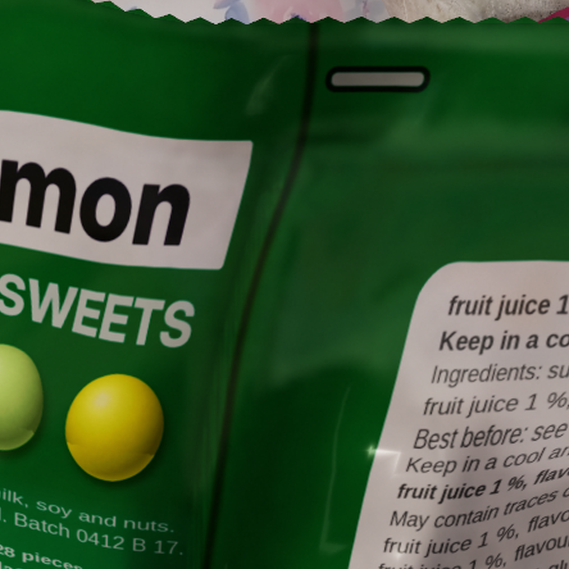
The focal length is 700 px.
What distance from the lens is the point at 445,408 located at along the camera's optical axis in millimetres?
68

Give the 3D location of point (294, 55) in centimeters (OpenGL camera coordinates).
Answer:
(0.1, 2.0, -6.1)

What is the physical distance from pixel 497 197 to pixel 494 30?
0.62 inches

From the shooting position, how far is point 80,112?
68 millimetres

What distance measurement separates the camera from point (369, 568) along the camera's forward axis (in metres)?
0.075

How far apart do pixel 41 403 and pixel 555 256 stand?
5.4 cm

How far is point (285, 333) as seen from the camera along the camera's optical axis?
65mm

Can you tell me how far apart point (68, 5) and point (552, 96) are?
0.147 ft

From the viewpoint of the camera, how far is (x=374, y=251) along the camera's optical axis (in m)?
0.066

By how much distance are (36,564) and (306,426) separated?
3.6cm

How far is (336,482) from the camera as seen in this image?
0.235ft

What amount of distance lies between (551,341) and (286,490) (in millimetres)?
29

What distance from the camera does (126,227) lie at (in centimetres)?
7.0

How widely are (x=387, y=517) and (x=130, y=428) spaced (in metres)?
0.028

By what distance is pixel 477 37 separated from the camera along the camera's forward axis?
2.38 inches

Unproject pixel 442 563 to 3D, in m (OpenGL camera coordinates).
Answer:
(0.016, -0.028, -0.073)

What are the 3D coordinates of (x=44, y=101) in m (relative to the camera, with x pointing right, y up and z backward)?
(-0.023, 0.018, -0.068)

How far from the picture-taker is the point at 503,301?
0.067 metres
